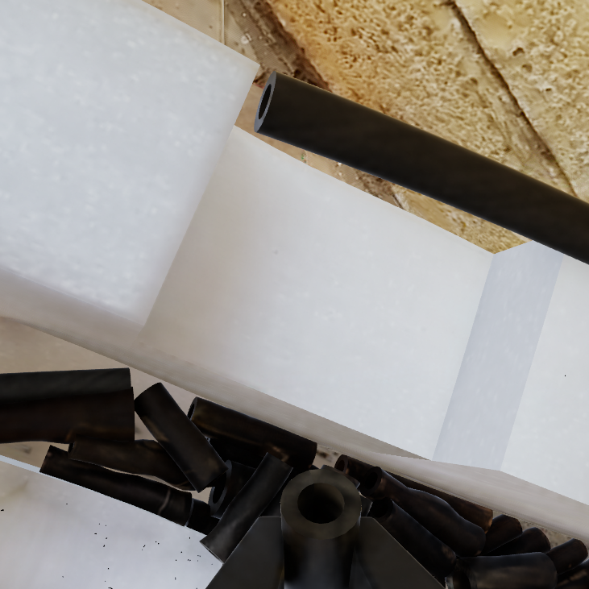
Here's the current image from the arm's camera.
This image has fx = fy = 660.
<question>distance camera the spot at column 265, row 304</question>
<answer>approx. 0.154 metres</answer>
<question>how far between the spot at column 518, row 3 and the long black tube seen at column 451, row 175</question>
<answer>approx. 0.388 metres</answer>
<question>Give me the range from the camera to the long black tube seen at column 451, row 175.</question>
<answer>approx. 0.130 metres</answer>
<question>For my depth test, please say which of the spot at column 435, row 586 and the spot at column 126, row 427 is the farther object.</question>
<answer>the spot at column 126, row 427</answer>
<question>Please determine how far apart the spot at column 471, row 338 and the spot at column 126, row 427 are.</question>
<answer>approx. 0.120 metres</answer>
